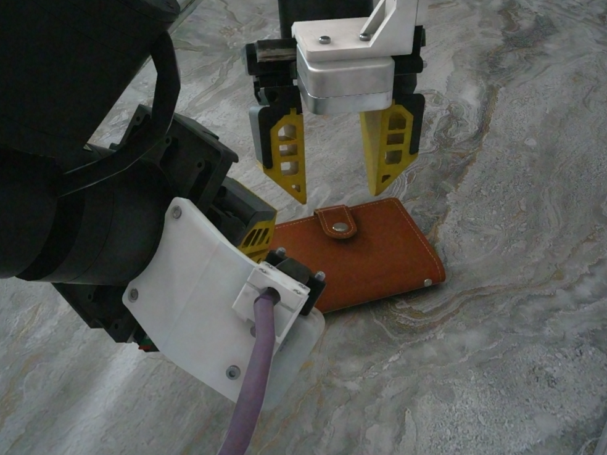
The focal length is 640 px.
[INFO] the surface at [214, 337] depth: 249 millimeters
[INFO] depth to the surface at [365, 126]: 413 millimeters
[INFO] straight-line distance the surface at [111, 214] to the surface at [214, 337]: 61 millimeters
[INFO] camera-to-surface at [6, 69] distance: 171 millimeters
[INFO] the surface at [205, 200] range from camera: 261 millimeters
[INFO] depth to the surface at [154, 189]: 260 millimeters
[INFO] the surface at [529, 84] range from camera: 597 millimeters
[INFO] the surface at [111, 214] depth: 239 millimeters
